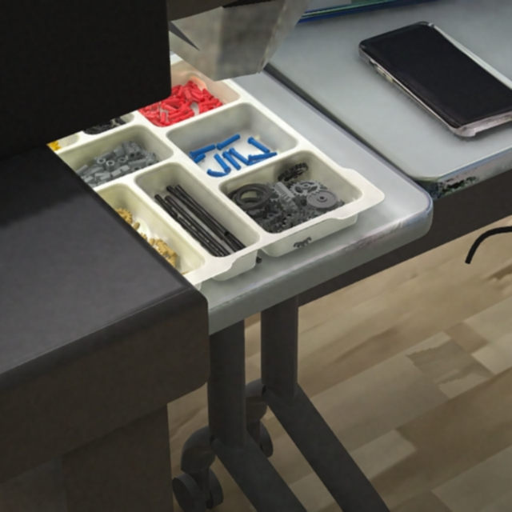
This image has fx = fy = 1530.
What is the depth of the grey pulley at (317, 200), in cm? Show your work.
Real size ~ 2.4 cm
Edges: (306, 200), (337, 200)
Apparent size = 337 - 306 = 31 px
Distance = focal length * real size / apparent size = 1530 * 2.4 / 31 = 118.5 cm
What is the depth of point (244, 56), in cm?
87.8
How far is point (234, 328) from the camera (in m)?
1.514
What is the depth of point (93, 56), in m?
0.527
